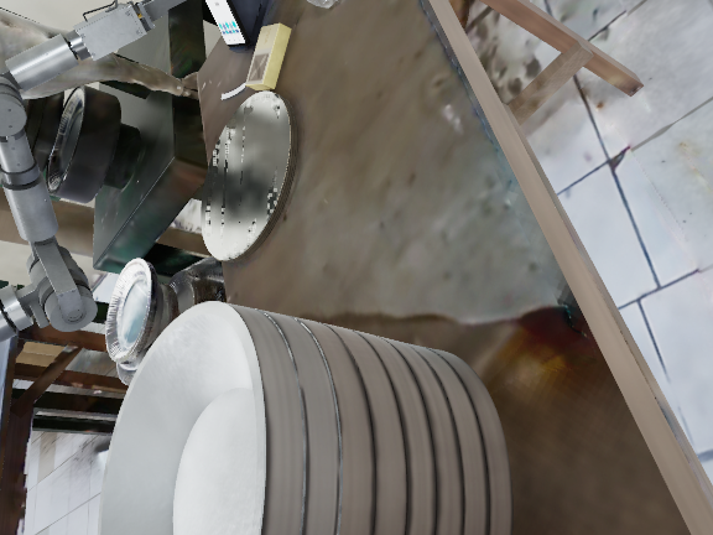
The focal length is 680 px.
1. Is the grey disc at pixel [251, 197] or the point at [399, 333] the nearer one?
point at [399, 333]
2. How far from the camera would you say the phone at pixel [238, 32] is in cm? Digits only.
105.2
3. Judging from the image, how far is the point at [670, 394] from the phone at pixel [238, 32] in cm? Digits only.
98.2
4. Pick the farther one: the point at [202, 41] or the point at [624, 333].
point at [202, 41]
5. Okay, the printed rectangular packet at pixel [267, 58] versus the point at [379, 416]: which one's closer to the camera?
point at [379, 416]
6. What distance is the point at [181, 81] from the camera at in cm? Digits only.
133.2
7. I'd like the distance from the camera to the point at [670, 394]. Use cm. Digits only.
125.7
